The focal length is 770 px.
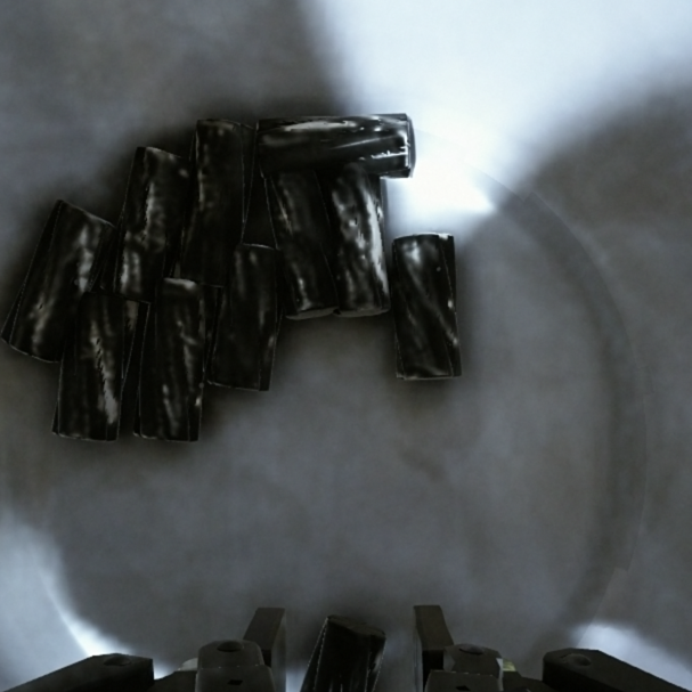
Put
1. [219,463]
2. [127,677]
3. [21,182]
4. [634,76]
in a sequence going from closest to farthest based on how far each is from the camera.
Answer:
[127,677] → [634,76] → [21,182] → [219,463]

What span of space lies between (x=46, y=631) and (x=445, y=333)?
0.438 feet

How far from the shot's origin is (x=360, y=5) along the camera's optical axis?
180 millimetres

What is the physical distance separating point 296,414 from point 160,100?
0.09 m

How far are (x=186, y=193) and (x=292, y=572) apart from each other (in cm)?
10.7

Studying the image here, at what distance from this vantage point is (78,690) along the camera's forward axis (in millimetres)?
125

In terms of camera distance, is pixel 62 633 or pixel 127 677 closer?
pixel 127 677

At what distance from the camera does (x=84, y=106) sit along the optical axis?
0.19m

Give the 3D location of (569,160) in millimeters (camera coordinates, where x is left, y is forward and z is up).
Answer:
(-57, 196, 47)

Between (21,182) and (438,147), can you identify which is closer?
(21,182)

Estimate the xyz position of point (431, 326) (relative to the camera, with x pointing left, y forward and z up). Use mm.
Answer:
(-22, 203, 5)

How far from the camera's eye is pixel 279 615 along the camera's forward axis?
0.18 meters

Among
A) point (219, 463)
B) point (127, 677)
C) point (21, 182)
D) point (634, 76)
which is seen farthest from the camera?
point (219, 463)

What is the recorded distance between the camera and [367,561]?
21.2 centimetres

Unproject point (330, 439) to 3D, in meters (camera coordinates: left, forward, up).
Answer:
(0.004, 0.215, -0.026)

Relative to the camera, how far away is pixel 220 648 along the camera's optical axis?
0.14 meters

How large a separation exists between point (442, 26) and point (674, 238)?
74 mm

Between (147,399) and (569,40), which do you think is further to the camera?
(147,399)

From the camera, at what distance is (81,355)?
20.4 centimetres

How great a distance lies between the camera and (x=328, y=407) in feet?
0.71

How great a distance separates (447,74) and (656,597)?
0.464 feet

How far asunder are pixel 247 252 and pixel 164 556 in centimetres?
8.6

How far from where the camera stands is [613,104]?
6.83 inches
